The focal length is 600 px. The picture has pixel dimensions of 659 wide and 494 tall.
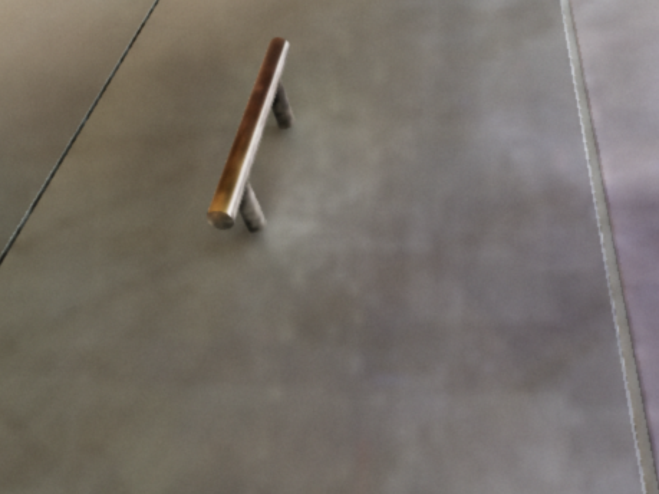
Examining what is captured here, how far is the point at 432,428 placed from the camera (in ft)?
0.670

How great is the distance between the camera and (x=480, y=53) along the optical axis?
1.096ft

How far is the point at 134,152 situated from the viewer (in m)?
0.352

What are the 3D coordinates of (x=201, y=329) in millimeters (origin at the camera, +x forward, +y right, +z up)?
(253, -55, -35)

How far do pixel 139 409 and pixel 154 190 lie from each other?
13.4 cm

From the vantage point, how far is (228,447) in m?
0.215

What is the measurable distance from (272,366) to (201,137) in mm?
166

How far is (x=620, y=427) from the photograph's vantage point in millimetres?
193

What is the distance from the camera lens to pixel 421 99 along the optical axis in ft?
1.051

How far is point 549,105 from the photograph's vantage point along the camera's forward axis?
29.5 centimetres

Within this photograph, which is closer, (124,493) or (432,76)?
(124,493)

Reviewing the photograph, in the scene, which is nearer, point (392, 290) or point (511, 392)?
point (511, 392)

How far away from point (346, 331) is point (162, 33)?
1.030 ft

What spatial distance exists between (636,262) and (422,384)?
9.0 centimetres

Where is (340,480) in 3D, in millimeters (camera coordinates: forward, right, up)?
(199, 3, -77)

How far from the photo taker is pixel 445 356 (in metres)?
0.220

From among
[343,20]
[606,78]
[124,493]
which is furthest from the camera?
[343,20]

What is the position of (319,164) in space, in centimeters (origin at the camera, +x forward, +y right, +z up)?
(30.6, -0.6, 4.2)

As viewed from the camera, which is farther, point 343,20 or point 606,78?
point 343,20

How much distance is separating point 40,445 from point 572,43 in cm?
32.7

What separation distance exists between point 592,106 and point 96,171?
26.5 cm

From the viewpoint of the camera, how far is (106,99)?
0.402 metres

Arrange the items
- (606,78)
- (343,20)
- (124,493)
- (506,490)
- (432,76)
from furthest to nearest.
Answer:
(343,20), (432,76), (606,78), (124,493), (506,490)
